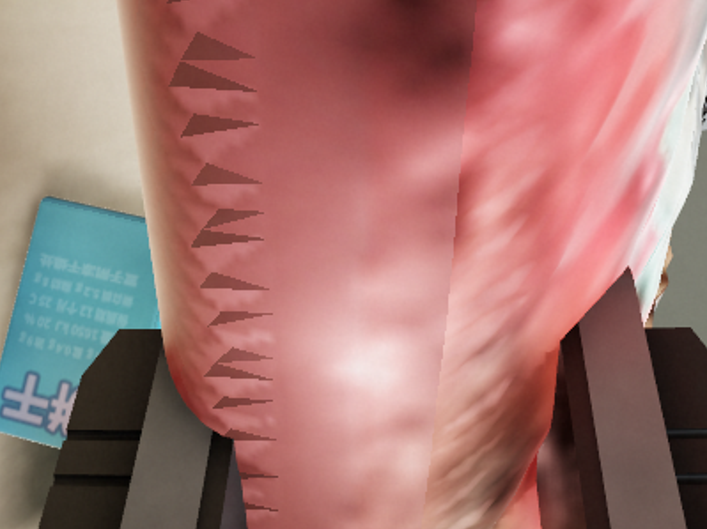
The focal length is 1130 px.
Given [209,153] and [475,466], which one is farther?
[475,466]

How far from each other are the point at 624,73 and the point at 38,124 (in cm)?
23.0

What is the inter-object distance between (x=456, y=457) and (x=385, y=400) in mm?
11

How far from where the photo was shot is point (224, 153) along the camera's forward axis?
0.063m

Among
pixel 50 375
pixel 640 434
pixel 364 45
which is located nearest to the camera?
pixel 364 45

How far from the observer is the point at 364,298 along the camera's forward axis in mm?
70

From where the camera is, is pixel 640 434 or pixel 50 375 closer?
pixel 640 434

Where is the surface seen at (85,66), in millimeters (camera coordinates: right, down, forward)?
(-68, -51, 295)

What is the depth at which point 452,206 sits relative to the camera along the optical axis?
66 mm

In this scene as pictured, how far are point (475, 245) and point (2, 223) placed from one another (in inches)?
8.80

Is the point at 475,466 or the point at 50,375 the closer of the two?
the point at 475,466

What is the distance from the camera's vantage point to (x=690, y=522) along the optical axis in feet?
0.256

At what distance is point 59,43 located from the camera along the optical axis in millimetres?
281

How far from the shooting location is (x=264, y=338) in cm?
7.2

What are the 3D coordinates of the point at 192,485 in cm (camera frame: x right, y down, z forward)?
(-1.1, 1.5, 7.8)

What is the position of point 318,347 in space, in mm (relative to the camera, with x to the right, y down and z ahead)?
(-2, 5, 73)

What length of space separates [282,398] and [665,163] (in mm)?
36

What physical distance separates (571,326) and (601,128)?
0.020 m

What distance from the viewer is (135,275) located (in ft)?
0.909

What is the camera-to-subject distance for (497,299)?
0.074 m

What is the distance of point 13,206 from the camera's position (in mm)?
277

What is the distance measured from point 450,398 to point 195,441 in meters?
0.018

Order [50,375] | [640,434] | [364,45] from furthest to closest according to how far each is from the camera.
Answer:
1. [50,375]
2. [640,434]
3. [364,45]
